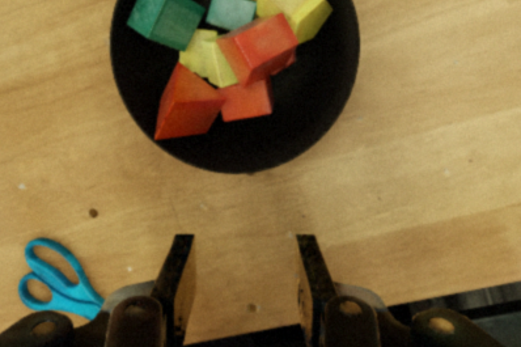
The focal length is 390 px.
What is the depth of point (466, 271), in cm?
33.4
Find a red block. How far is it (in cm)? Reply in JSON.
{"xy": [267, 33], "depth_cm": 25.8}
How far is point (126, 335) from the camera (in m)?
0.084
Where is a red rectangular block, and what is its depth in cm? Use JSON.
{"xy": [261, 91], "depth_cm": 29.0}
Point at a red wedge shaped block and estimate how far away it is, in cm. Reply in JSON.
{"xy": [191, 106], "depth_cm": 27.5}
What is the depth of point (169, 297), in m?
0.100
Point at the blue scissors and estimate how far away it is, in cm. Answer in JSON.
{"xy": [85, 304], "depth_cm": 38.7}
